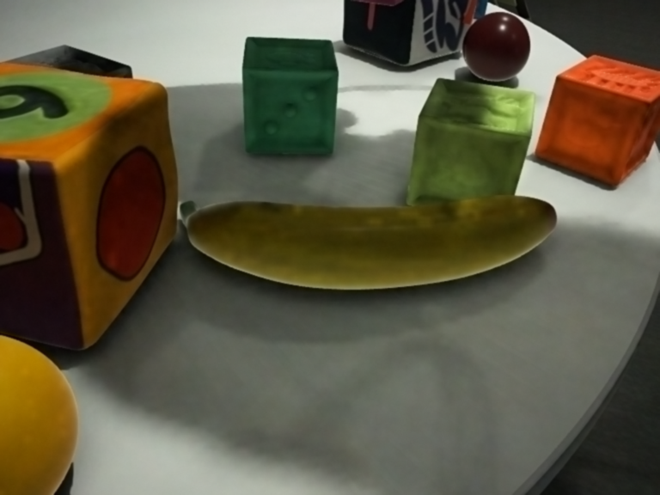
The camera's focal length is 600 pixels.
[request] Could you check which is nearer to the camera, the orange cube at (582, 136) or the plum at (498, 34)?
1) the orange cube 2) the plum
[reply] 1)
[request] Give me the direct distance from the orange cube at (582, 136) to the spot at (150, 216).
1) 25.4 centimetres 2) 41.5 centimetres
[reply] 1)
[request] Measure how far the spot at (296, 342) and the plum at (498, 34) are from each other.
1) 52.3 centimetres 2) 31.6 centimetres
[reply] 2)
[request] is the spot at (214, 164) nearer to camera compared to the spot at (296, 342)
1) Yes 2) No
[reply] 2)
